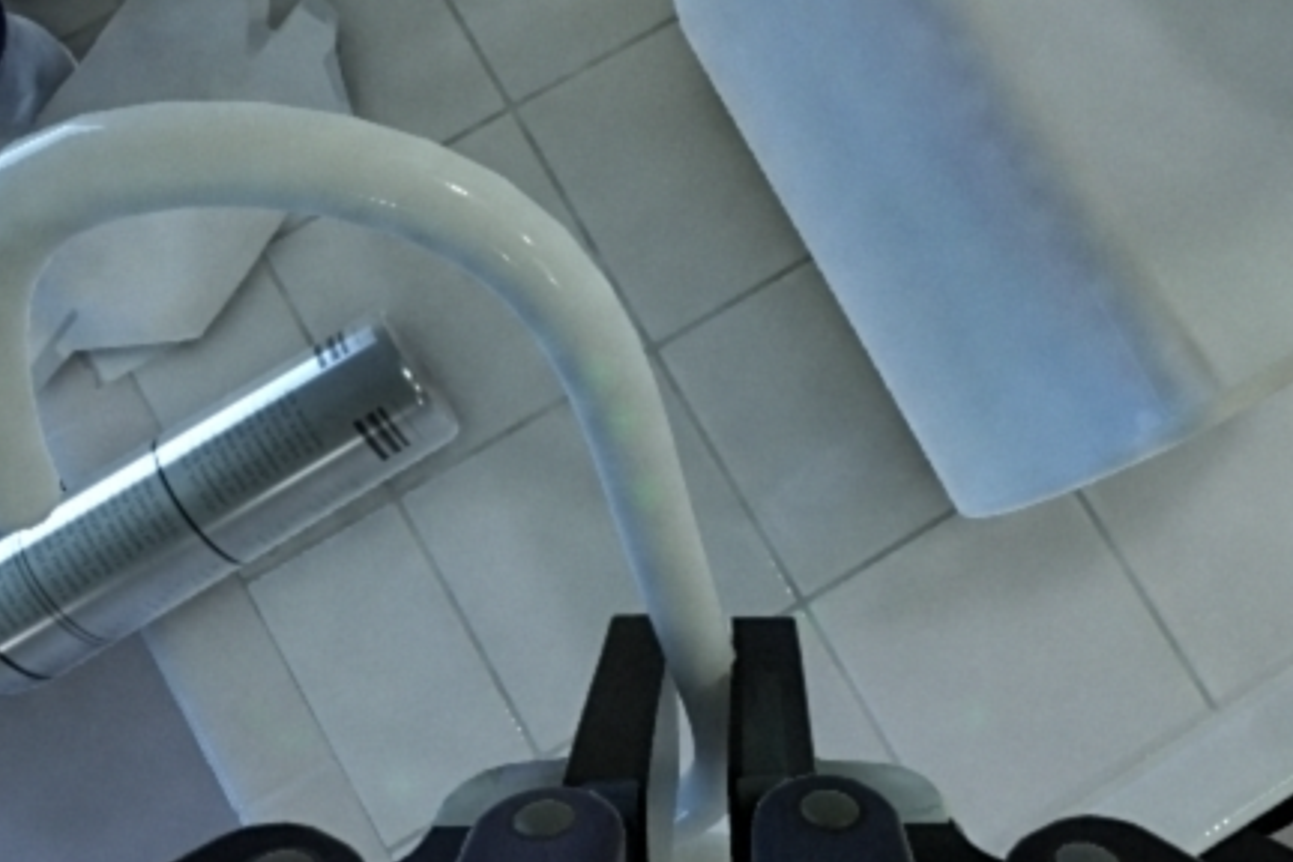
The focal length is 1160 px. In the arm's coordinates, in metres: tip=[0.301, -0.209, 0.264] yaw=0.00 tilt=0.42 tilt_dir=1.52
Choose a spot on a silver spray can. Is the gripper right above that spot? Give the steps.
Silver spray can: pixel (94, 552)
Where the gripper would land: (707, 620)
Offset right in the image ≈ -0.199 m
Offset up in the image ≈ 0.023 m
Image right, in the arm's axes = (cos(yaw), sin(yaw)) = (cos(0.00), sin(0.00)) = (1.000, 0.000)
Image up, in the arm's axes = (-sin(yaw), cos(yaw)) = (0.000, 1.000)
Move = offset right × image right + offset up × image up = -0.199 × (1.000, 0.000) + 0.023 × (0.000, 1.000) = (-0.199, 0.023) m
New position = tip + move = (0.301, -0.209) + (-0.199, 0.023) = (0.102, -0.186) m
Length of the move = √((-0.199)² + 0.023²) = 0.200 m
Lined up (within 0.02 m)? 0.200 ≥ 0.02, so no
